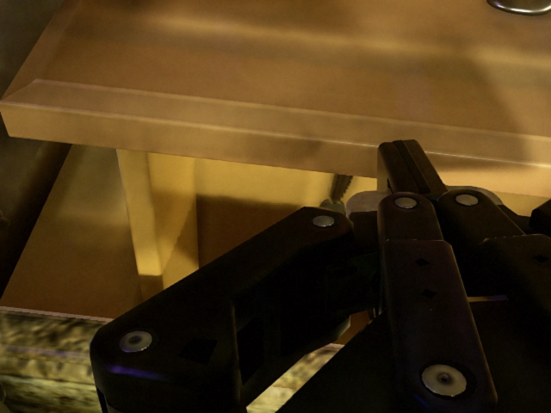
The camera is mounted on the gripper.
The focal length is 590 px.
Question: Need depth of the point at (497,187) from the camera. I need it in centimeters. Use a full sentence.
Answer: From where the picture was taken, the point at (497,187) is about 19.8 cm away.

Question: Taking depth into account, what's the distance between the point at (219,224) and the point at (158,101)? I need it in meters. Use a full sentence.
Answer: Between the point at (219,224) and the point at (158,101), the distance is 0.245 m.

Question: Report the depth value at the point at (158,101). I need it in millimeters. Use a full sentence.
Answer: The distance between the lens and the point at (158,101) is 191 mm.

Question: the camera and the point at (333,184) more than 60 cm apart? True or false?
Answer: False

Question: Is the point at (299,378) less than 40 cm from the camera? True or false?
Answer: True

